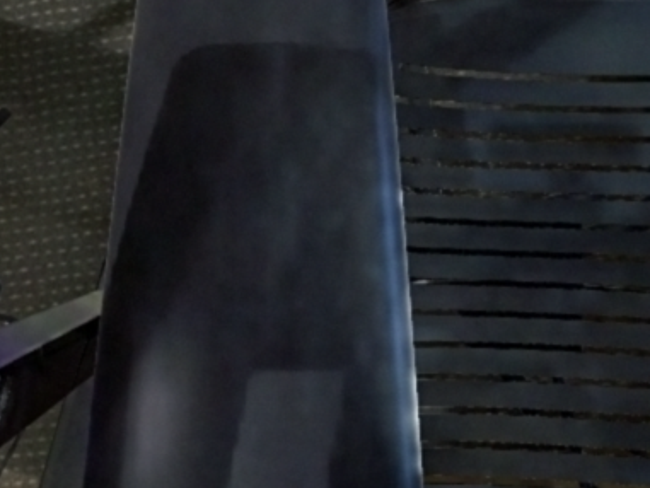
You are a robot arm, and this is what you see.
From the lens, the spot at x=14, y=7 is about seventy-two centimetres away.
The distance from the camera to the spot at x=217, y=5 is seven centimetres.
The range from the camera to the spot at x=439, y=323 is thirty-eight centimetres.
